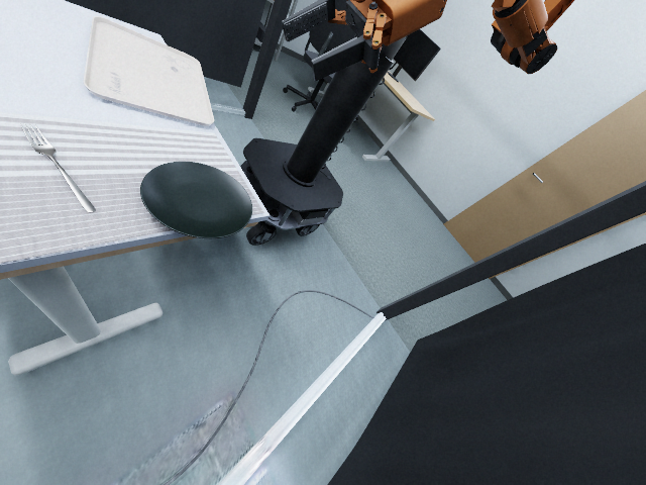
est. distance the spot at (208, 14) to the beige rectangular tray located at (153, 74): 1217 mm.
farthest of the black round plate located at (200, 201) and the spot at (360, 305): The spot at (360, 305).
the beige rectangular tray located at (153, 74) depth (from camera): 630 mm.
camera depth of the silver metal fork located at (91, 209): 367 mm.
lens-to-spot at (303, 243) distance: 1440 mm.
